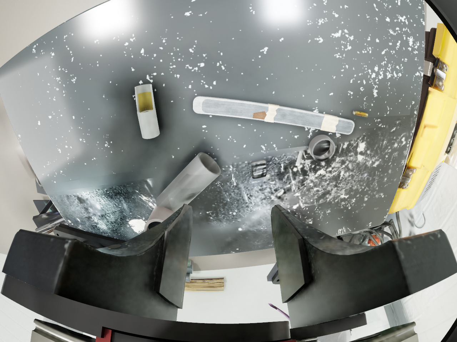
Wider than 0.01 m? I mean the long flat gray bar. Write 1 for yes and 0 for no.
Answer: 1
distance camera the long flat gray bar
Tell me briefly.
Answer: The long flat gray bar sits about 0.239 m away.
